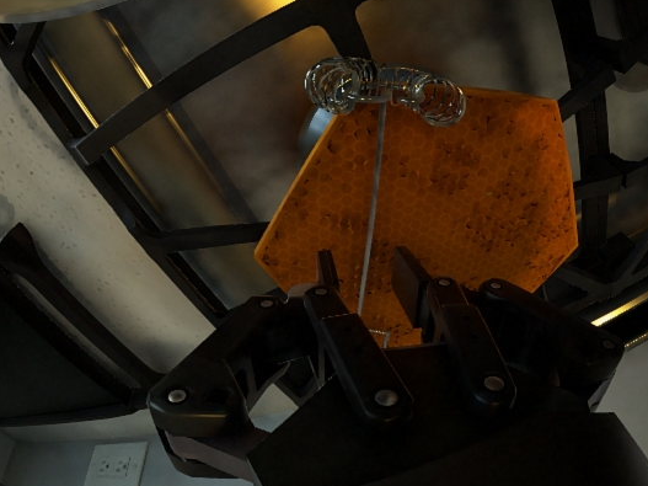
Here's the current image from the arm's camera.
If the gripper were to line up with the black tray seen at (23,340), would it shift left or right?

left

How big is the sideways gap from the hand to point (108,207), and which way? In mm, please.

155 mm left

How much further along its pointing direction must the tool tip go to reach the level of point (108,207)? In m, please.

approx. 0.069 m

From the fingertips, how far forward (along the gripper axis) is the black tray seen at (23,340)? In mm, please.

approx. 85 mm

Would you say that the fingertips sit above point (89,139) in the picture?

no

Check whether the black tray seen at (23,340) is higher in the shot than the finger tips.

no

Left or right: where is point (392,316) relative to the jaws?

right

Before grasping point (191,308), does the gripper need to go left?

yes

